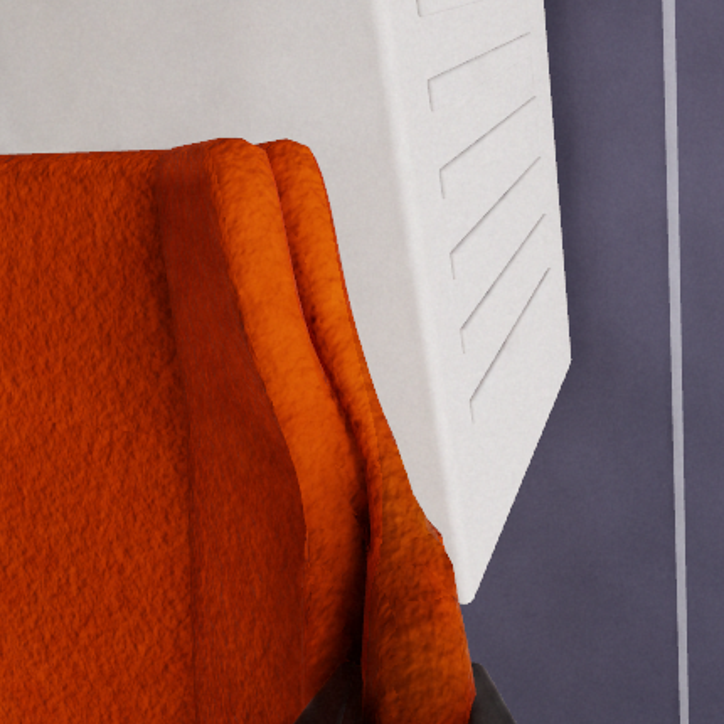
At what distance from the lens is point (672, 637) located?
382mm

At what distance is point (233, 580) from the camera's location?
4.00 inches

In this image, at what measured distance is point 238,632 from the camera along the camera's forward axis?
102mm

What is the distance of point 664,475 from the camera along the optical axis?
0.34 meters

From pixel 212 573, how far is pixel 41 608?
32 mm

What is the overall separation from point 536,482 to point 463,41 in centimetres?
23.5

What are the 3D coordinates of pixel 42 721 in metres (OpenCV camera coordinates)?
(-0.044, 0.051, 0.126)

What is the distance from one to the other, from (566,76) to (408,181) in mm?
154

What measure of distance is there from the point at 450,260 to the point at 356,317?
0.03 meters

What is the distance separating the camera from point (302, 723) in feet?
0.23

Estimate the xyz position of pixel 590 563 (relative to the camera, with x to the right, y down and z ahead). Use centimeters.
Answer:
(11.0, 9.4, 38.2)

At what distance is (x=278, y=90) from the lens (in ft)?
0.54

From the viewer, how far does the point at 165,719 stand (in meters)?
0.12

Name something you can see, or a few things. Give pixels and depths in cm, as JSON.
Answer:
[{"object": "orange folded towel", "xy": [85, 633], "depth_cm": 11.9}]

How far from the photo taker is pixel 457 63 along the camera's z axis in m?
0.18
